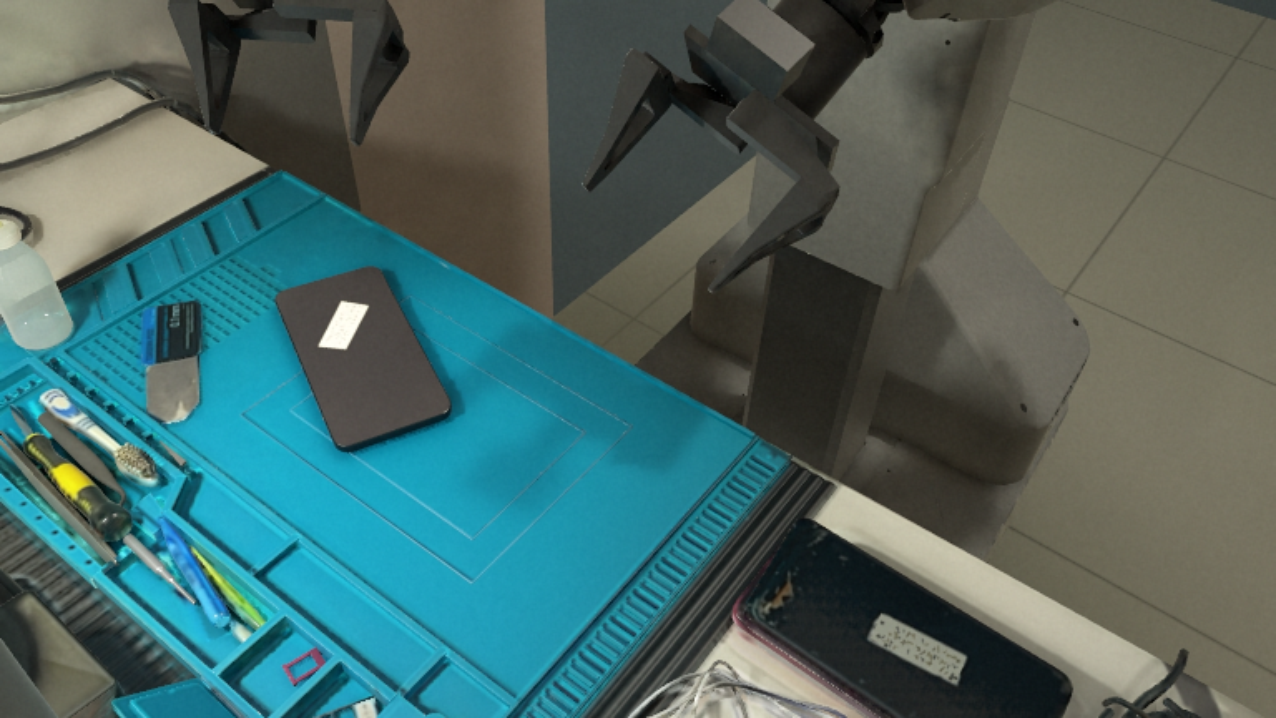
(1) gripper aperture needed for the dark phone at pixel x=369, y=338 in centimetres? Digits only.
Solution: 7.6
(2) Give the 3D distance separating the toothbrush at pixel x=55, y=404 and the dark grey cord at pixel x=24, y=97. (in centimetres) Digits only.
Solution: 36.9
(3) How much distance lies between the dark phone at pixel x=369, y=338 and the translucent squeeze bottle at pixel x=25, y=268, point to point in centimetres? Digits only.
Solution: 21.0
(4) How do the translucent squeeze bottle at pixel x=25, y=268 and the dark grey cord at pixel x=24, y=97 compare, which is closer to the camera?
Solution: translucent squeeze bottle
